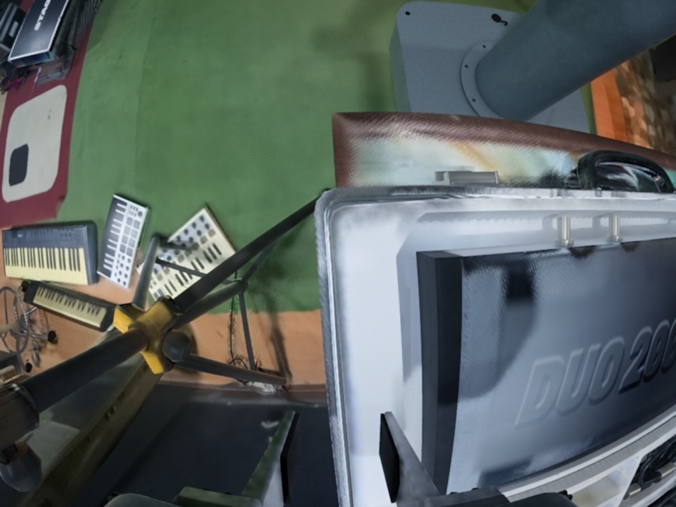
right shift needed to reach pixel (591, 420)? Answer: Yes
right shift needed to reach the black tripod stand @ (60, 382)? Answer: No
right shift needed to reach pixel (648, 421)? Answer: Yes
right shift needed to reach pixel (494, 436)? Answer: Yes
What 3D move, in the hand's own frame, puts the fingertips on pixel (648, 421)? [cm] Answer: Right 30.2cm, down 5.8cm, forward 1.3cm
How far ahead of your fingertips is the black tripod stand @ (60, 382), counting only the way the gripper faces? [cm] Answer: 6.1cm
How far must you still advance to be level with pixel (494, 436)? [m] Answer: 0.006m
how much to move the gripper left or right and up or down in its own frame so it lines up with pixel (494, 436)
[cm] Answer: Right 10.2cm, down 1.5cm
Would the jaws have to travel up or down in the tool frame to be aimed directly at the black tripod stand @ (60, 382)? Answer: Down
